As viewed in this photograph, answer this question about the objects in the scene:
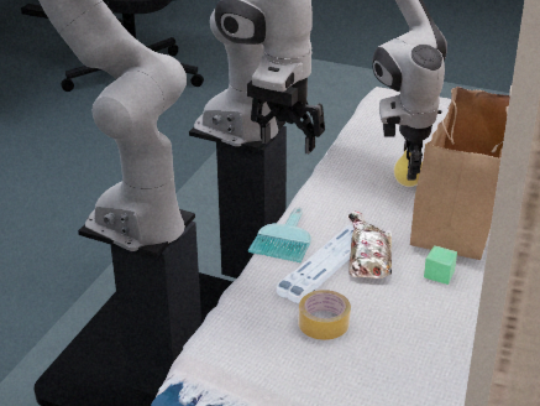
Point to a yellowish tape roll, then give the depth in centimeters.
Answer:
(315, 327), 180.4 centimeters

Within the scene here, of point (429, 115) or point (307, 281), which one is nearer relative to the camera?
point (307, 281)

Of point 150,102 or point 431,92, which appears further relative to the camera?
point 431,92

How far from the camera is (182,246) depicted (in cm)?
212.6

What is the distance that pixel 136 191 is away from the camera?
2.013 m

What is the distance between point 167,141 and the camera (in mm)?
1994

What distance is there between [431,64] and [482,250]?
16.16 inches

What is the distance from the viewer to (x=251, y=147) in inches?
95.50

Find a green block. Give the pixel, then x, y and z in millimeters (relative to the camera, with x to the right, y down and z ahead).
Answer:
[445, 260], at (364, 119, 1945)

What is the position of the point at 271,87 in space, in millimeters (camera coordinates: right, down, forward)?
(2, -206, 1683)

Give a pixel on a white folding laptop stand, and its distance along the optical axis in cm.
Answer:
[331, 263], 199.8 cm

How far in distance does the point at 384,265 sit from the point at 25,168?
218.3 cm

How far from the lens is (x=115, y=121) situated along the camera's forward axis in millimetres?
1840

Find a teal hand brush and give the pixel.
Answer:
[300, 237]

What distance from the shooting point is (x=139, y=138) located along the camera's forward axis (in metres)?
1.902

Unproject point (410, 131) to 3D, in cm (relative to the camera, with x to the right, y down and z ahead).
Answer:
(32.0, -16.1, 213.1)

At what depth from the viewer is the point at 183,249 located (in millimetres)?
2135

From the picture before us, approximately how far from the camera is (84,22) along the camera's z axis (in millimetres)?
1857

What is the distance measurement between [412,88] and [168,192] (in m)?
0.573

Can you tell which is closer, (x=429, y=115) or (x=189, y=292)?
(x=429, y=115)

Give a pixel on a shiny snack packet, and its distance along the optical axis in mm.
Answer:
[365,246], 2007 mm

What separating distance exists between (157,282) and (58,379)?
24.12 inches
